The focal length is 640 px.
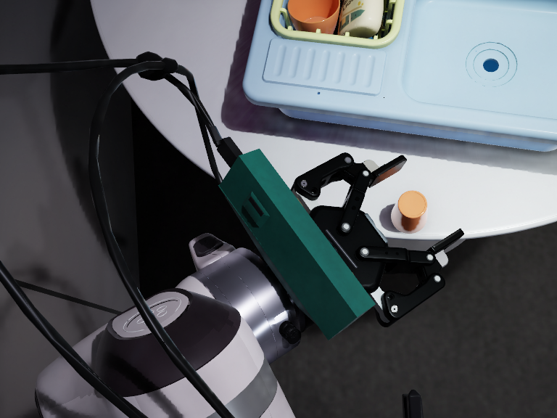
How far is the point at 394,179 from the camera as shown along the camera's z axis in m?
0.740

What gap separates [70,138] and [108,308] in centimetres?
42.5

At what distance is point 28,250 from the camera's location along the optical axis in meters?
1.225

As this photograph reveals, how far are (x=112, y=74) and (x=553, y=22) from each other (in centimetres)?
140.8

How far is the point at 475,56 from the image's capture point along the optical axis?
728 millimetres

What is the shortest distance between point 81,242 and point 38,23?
0.497 m

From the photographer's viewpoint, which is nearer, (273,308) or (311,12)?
(273,308)

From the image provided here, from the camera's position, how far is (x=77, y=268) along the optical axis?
4.730 feet

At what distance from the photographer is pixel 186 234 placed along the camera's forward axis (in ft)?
6.165

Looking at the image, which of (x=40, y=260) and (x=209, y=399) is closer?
(x=209, y=399)

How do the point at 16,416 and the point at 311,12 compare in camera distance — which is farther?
the point at 16,416

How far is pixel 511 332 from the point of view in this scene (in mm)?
1696

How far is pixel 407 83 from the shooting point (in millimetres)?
725

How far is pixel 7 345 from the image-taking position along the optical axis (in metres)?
1.105

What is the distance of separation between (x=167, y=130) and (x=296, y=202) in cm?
40.5

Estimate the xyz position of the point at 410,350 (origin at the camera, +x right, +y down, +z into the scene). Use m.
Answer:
(0.356, 0.379, 1.716)

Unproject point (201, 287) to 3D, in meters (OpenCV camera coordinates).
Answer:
(-0.054, 0.055, 0.451)
